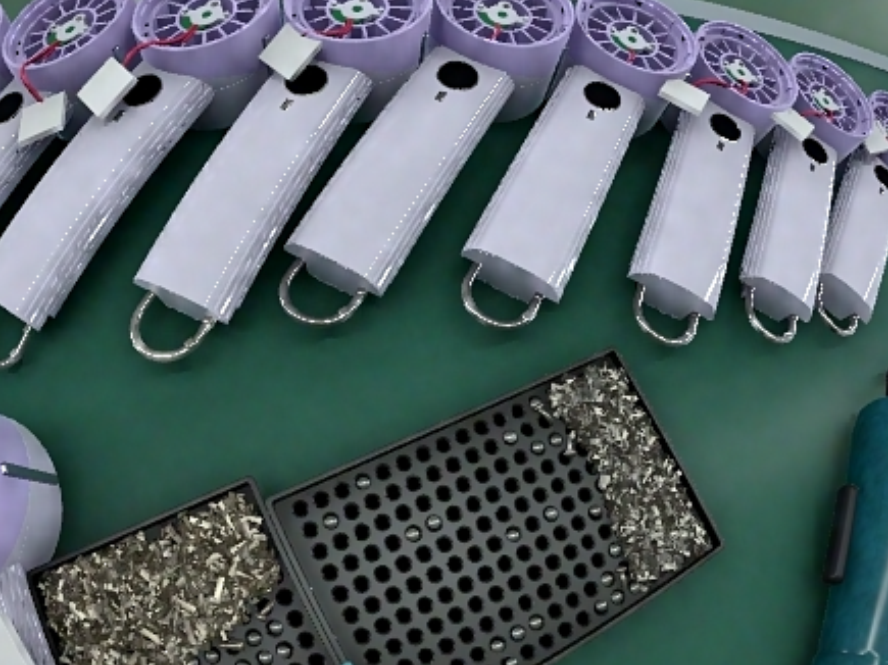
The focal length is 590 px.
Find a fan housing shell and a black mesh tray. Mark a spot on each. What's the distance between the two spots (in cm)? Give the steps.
Fan housing shell: at (76, 205), depth ≈ 16.9 cm
Black mesh tray: at (460, 568), depth ≈ 17.8 cm
Offset across the image ≈ 18.7 cm
Depth offset = 17.8 - 16.9 = 0.9 cm
Total distance = √(offset across the image² + depth offset²) = √(18.7² + 0.9²) = 18.7 cm
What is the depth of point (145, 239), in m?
0.20
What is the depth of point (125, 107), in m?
0.18
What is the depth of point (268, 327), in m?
0.20
